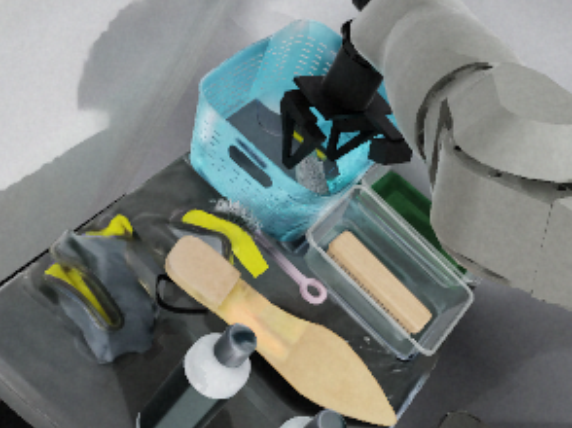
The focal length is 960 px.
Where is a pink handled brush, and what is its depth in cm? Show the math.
Pixel: (261, 240)
Edge pixels: (220, 198), (324, 298)
Apparent size = √((324 - 220)² + (298 - 198)²) = 144 px
True size ≈ 15.5 cm
Depth = focal length · true size / apparent size = 960 · 15.5 / 144 = 103.3 cm
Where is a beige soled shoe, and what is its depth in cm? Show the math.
Pixel: (343, 378)
Edge pixels: (165, 260), (388, 427)
Apparent size = √((388 - 165)² + (427 - 260)²) = 279 px
True size ≈ 26.9 cm
Depth = focal length · true size / apparent size = 960 · 26.9 / 279 = 92.6 cm
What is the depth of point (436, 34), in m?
0.726
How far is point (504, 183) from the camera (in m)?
0.546
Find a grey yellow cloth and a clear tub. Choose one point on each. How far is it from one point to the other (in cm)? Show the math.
Grey yellow cloth: pixel (119, 279), depth ≈ 88.5 cm
Clear tub: pixel (425, 285), depth ≈ 110.2 cm
Offset across the image ≈ 30.9 cm
Depth offset = 110.2 - 88.5 = 21.7 cm
Straight-line distance = √(offset across the image² + depth offset²) = √(30.9² + 21.7²) = 37.8 cm
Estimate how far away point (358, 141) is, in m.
1.091
